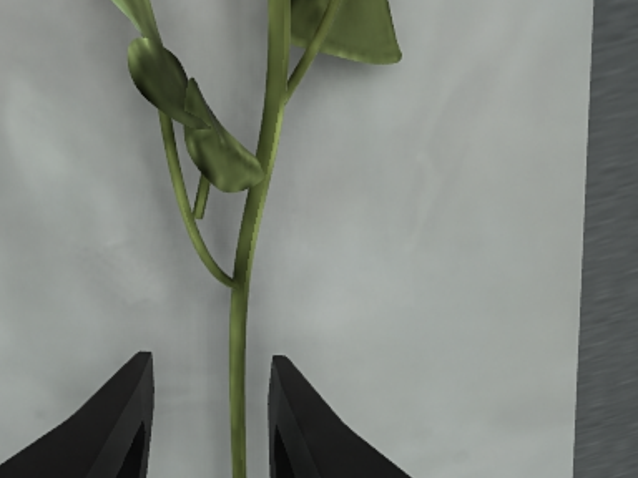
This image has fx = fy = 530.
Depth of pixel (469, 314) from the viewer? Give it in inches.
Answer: Roughly 6.0 inches
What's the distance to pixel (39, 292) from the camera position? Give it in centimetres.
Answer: Roughly 11.8 centimetres
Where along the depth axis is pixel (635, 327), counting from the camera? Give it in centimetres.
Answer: Roughly 112.9 centimetres
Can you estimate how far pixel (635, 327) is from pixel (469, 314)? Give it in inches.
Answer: Roughly 44.9 inches
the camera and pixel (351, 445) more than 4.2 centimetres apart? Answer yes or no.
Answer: Yes
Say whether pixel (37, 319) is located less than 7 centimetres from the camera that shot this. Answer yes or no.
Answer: No
